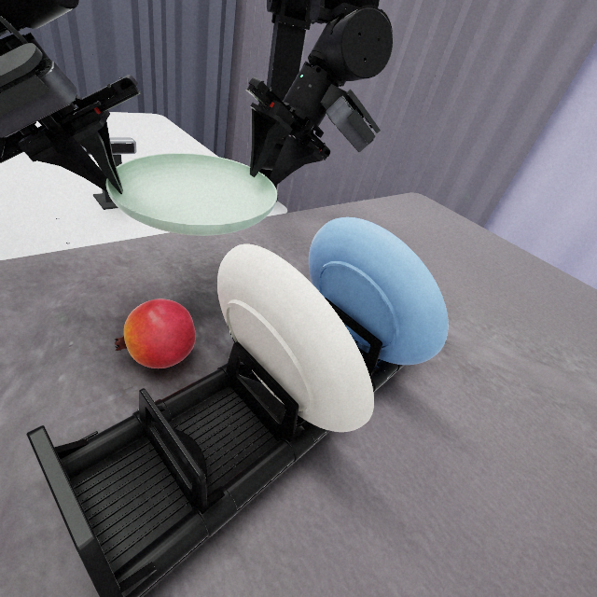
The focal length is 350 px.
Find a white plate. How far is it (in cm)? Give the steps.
Pixel: (285, 341)
Endpoints: (224, 257), (368, 421)
Apparent size = √((368 - 224)² + (421 - 257)²) = 218 px
Physical size ≈ 17.9 cm
Distance = focal length · physical size / apparent size = 350 · 17.9 / 218 = 28.7 cm
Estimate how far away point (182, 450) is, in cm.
26.1
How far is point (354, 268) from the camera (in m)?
0.366
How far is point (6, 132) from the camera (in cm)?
28.6
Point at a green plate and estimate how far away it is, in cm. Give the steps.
Pixel: (152, 189)
Endpoints: (106, 187), (275, 200)
Apparent size = √((275 - 106)² + (200 - 187)²) = 169 px
Physical size ≈ 20.1 cm
Distance = focal length · physical size / apparent size = 350 · 20.1 / 169 = 41.6 cm
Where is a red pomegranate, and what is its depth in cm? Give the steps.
Pixel: (173, 334)
Endpoints: (128, 316), (191, 351)
Apparent size = √((191 - 128)² + (351 - 316)²) = 72 px
Physical size ≈ 7.6 cm
Distance = focal length · physical size / apparent size = 350 · 7.6 / 72 = 36.9 cm
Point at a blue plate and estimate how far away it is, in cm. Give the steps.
Pixel: (363, 284)
Endpoints: (324, 224), (438, 352)
Apparent size = √((438 - 324)² + (352 - 224)²) = 171 px
Physical size ≈ 18.5 cm
Distance = focal length · physical size / apparent size = 350 · 18.5 / 171 = 37.9 cm
